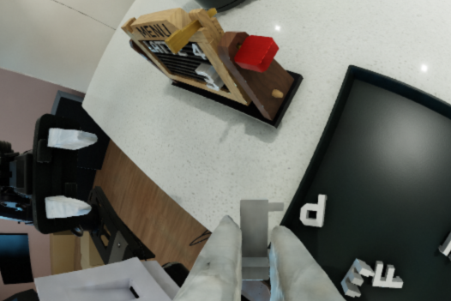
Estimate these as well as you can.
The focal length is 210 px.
To aim the arm at the wedge at (175,47), jog it 54 mm left and 99 mm up.
The distance from the camera to the red block at (266,49) comes out to 127 mm.
Lining the jaws up with the red block at (266,49) requires a translation of 10 mm right and 93 mm up.
The approach-axis offset between the TCP and the wedge at (175,47) is 73 mm.
